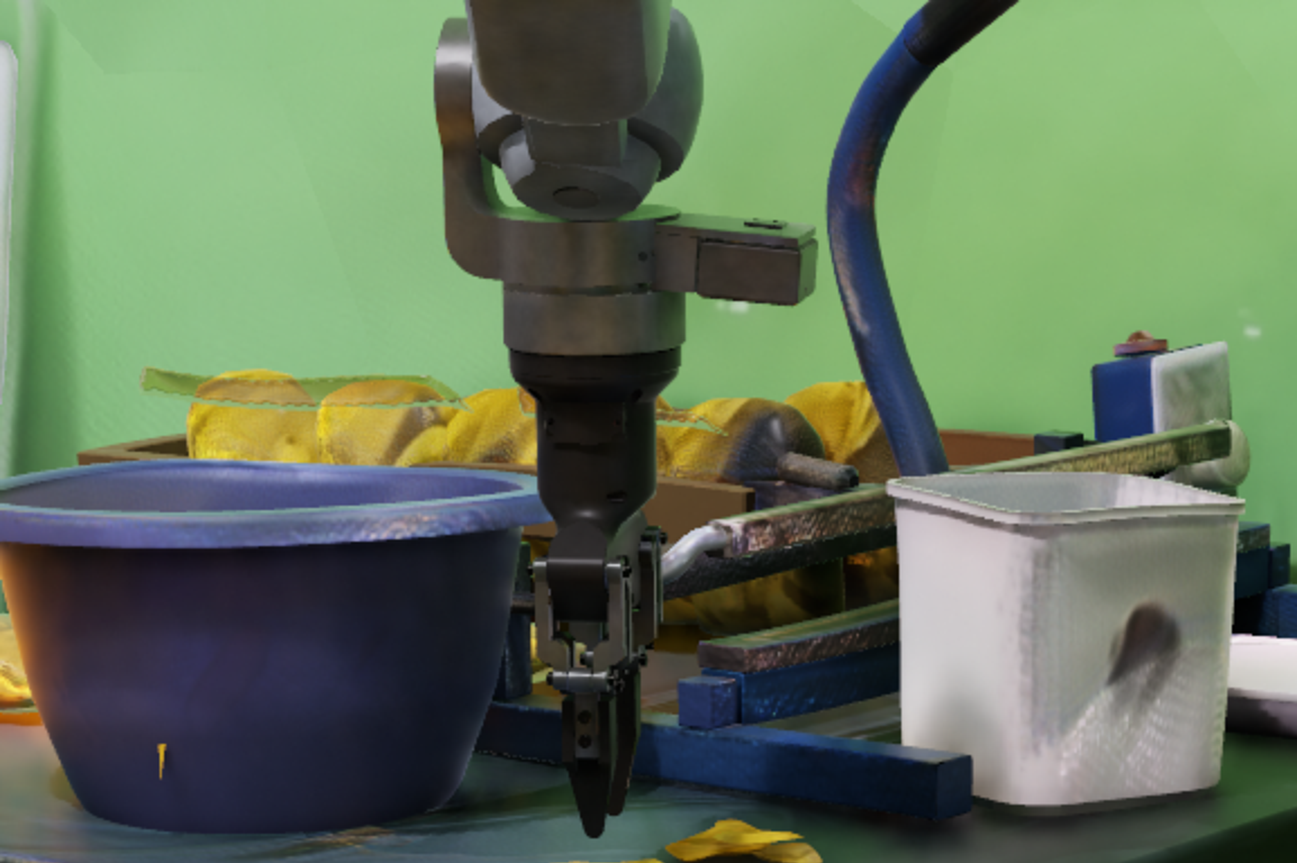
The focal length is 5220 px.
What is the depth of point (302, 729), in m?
2.242
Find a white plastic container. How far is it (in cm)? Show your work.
Location: (1091, 697)
Endpoints: (901, 643), (1231, 643)
Size in the image = 1231 - 901 = 330 px
Physical size ≈ 14.7 cm
Distance = focal length · physical size / size in the image = 5220 · 14.7 / 330 = 232.5 cm
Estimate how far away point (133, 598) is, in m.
2.225
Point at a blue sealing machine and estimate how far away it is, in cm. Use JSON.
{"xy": [1190, 416], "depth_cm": 274.9}
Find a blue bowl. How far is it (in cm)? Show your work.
Location: (340, 607)
Endpoints: (17, 646), (502, 646)
Size in the image = 502 - 17 = 485 px
Physical size ≈ 21.2 cm
Distance = focal length · physical size / size in the image = 5220 · 21.2 / 485 = 228.2 cm
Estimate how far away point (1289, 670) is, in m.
2.488
